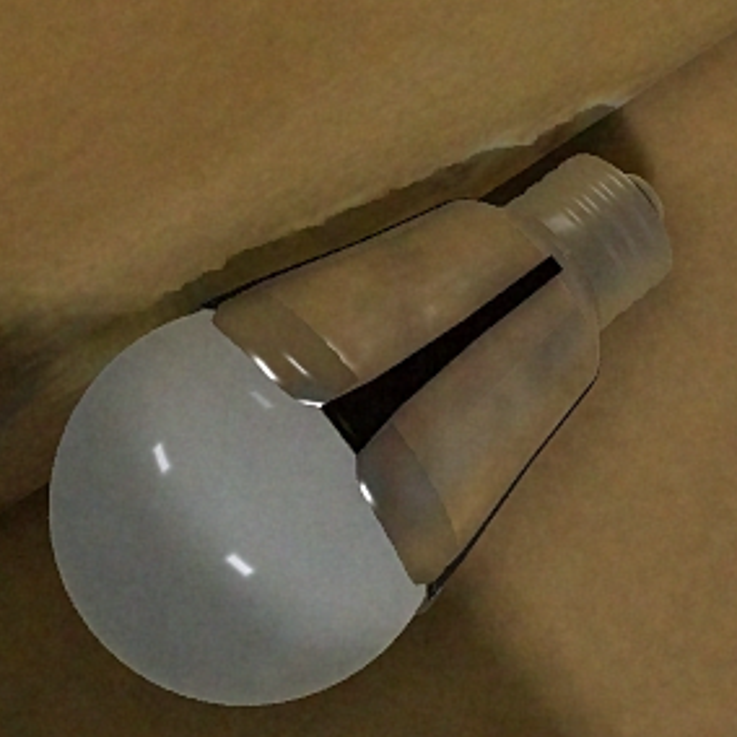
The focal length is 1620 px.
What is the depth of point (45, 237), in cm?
21.3
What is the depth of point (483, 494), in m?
0.24
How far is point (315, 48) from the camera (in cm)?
21.3
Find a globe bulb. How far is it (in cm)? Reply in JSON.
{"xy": [289, 551], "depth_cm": 21.6}
